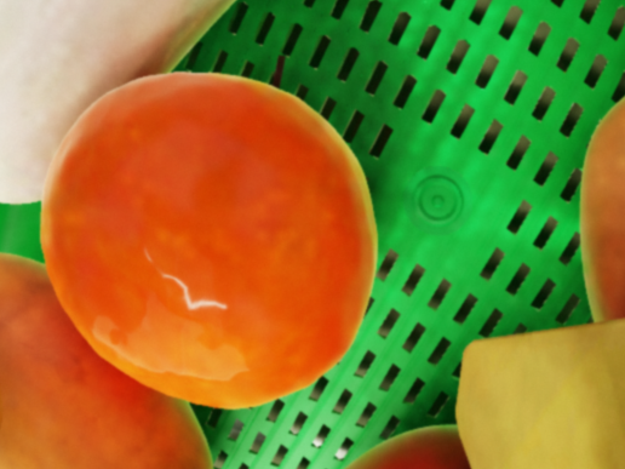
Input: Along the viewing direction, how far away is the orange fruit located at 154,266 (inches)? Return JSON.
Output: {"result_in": 3.1}
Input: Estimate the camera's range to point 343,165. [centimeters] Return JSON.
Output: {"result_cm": 8.9}
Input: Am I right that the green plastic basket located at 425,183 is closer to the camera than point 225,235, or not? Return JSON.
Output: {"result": false}
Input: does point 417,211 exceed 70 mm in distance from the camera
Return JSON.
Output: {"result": true}
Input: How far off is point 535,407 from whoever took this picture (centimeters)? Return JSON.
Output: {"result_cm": 6.7}
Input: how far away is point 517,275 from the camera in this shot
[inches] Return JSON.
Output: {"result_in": 5.2}
